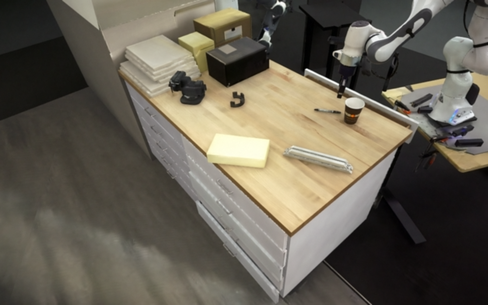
1. width check, the black box vs 1.8 feet: is it wider
No
2. If I drew a straight line from the silver aluminium profile at <308, 156> to the black jointed clamp at <190, 92>, how long would it be, in feet? Tell me briefly.
Looks like 2.5 feet.
3. Work out which of the black box and the brown paper cup is closer to the camera. Tell me briefly.
The brown paper cup is closer to the camera.
4. The black box, length end to end, in feet? Tell me briefly.
I'd say 1.2 feet.
